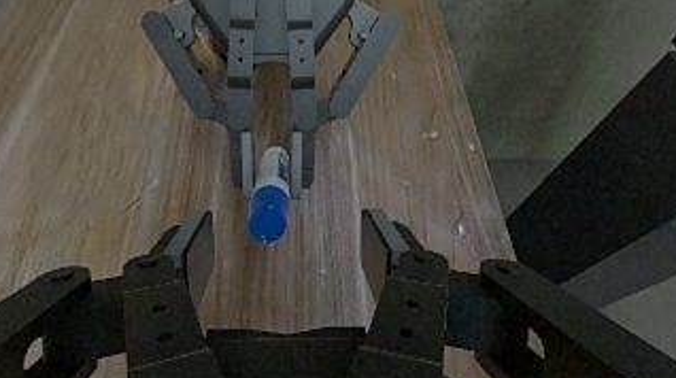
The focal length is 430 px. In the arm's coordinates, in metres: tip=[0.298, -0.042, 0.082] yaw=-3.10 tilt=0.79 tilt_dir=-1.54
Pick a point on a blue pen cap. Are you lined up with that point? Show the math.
Blue pen cap: at (271, 226)
Where the gripper would land if it went straight down: (287, 331)
Gap right in the image ≈ -0.006 m
Gap up in the image ≈ 0.015 m
Image right, in the arm's axes = (cos(yaw), sin(yaw)) = (cos(-3.10), sin(-3.10)) = (-0.999, -0.042)
Image up, in the arm's axes = (-sin(yaw), cos(yaw)) = (0.042, -0.999)
Move = gap right × image right + gap up × image up = -0.006 × (-0.999, -0.042) + 0.015 × (0.042, -0.999) = (0.007, -0.015) m
New position = tip + move = (0.298, -0.042) + (0.007, -0.015) = (0.305, -0.057) m
Distance to move = √(0.007² + (-0.015)²) = 0.017 m
Lined up (within 0.02 m)? 0.017 < 0.02, so yes
